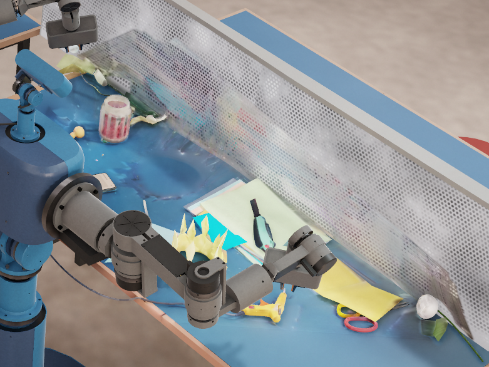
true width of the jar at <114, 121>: 0.3ft
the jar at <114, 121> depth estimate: 12.8ft
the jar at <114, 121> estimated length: 0.5ft
